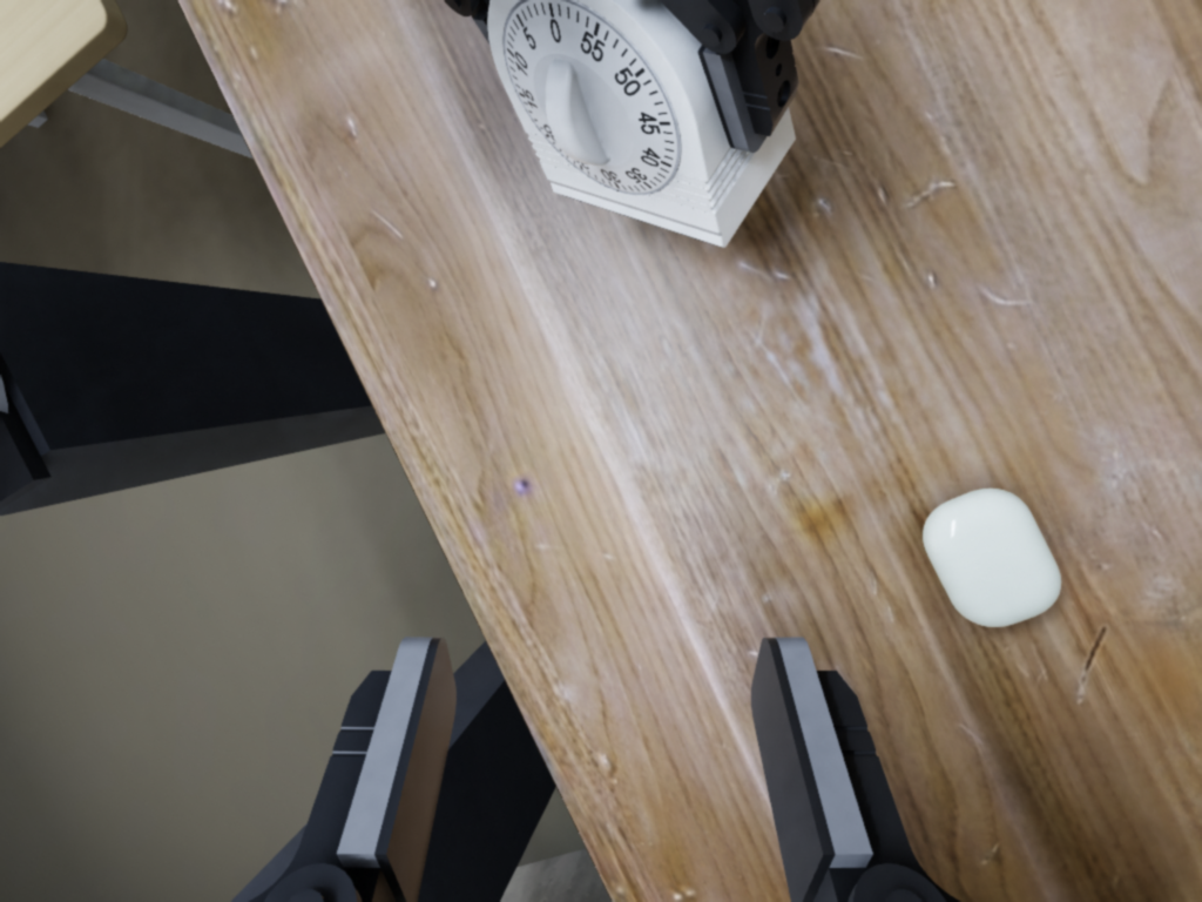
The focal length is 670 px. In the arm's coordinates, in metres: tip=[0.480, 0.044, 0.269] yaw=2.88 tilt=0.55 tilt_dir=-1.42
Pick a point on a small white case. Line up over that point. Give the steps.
Small white case: at (968, 527)
Spot straight below the gripper: (708, 470)
Gap right in the picture ≈ 0.113 m
Gap up in the picture ≈ -0.016 m
Picture right, in the arm's axes = (cos(yaw), sin(yaw)) = (cos(2.88), sin(2.88)) = (-0.966, 0.259)
Picture up, in the arm's axes = (-sin(yaw), cos(yaw)) = (-0.259, -0.966)
Move = gap right × picture right + gap up × picture up = 0.113 × (-0.966, 0.259) + (-0.016) × (-0.259, -0.966) = (-0.105, 0.045) m
New position = tip + move = (0.480, 0.044) + (-0.105, 0.045) = (0.375, 0.089) m
Distance to move = √((-0.105)² + 0.045²) = 0.114 m
Lined up already (within 0.02 m)? 0.114 ≥ 0.02, so no
